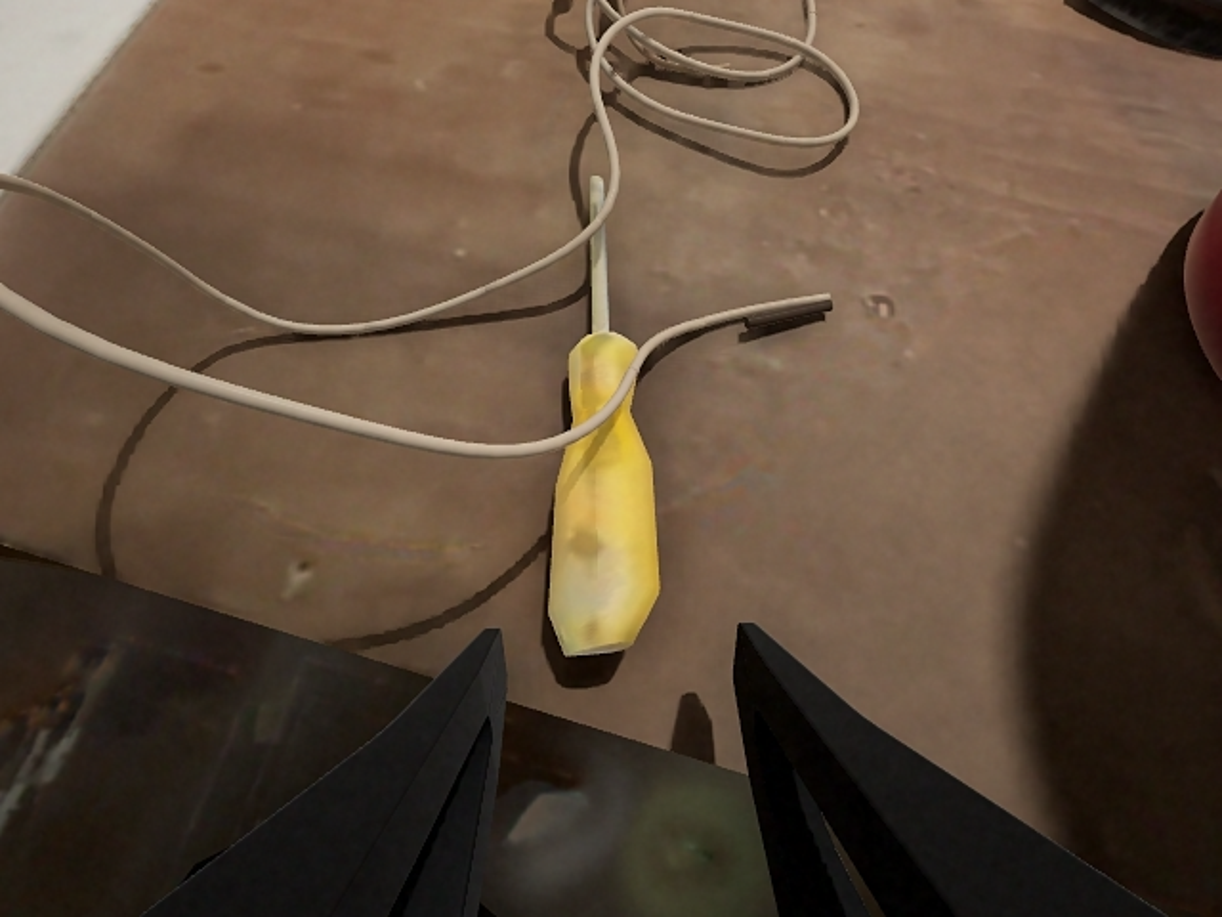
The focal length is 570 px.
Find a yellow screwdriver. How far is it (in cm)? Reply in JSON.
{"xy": [606, 606], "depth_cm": 11.0}
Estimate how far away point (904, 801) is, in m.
0.055
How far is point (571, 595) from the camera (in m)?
0.113
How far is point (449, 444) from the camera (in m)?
0.087
